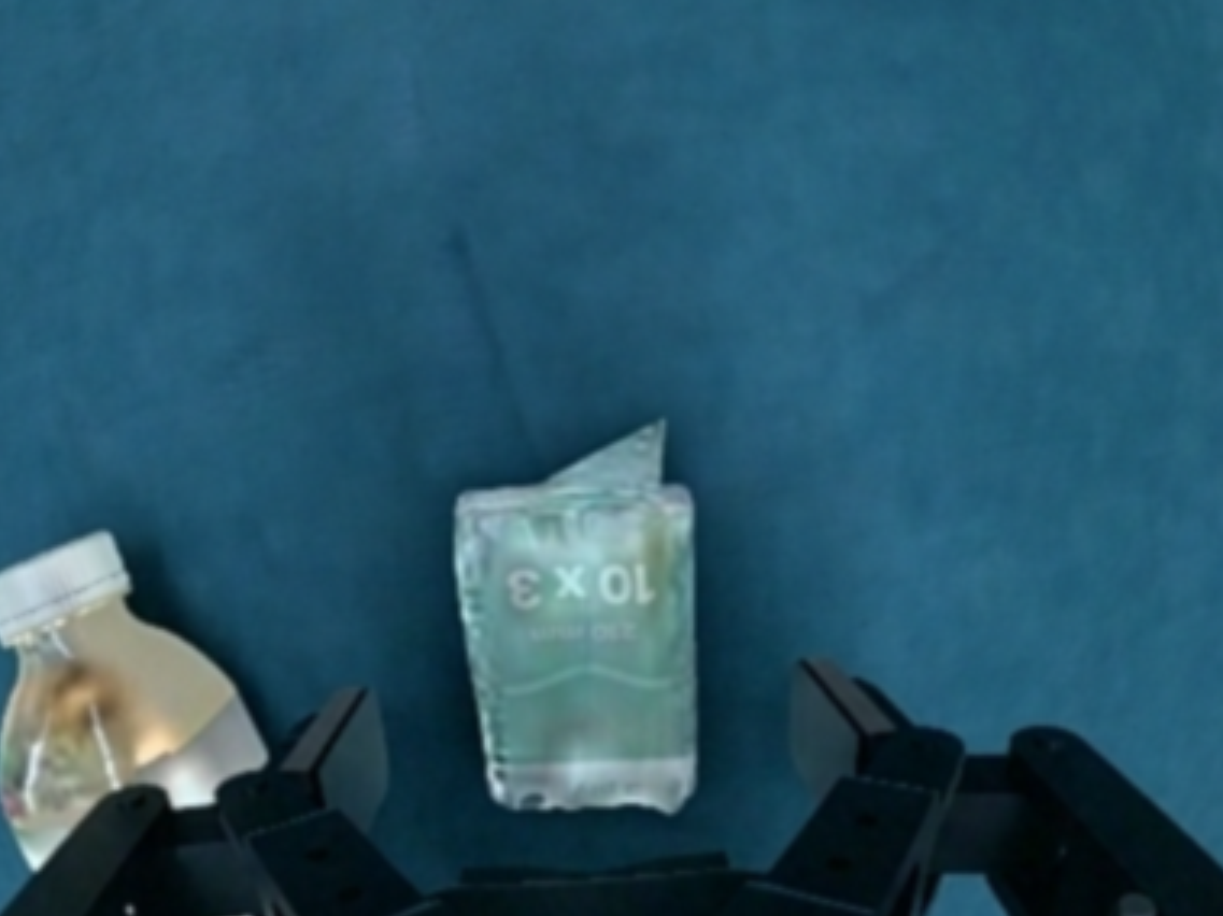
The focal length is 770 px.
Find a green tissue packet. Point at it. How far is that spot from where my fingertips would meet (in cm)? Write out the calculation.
Where the fingertips would meet: at (585, 714), depth: about 15.0 cm
Green tissue packet: at (605, 691), depth: about 16.7 cm
Forward = object depth - fingertip depth = 16.7 - 15.0 = 1.7 cm
Right of the fingertips: about 0.5 cm
Down from the fingertips: about -0.1 cm
Straight-line distance = sqrt(forward^2 + right^2 + down^2) = sqrt(1.7^2 + 0.5^2 + (-0.1)^2) = 1.8 cm
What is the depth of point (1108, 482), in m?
0.179
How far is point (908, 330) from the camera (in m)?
0.172
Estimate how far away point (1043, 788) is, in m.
0.083
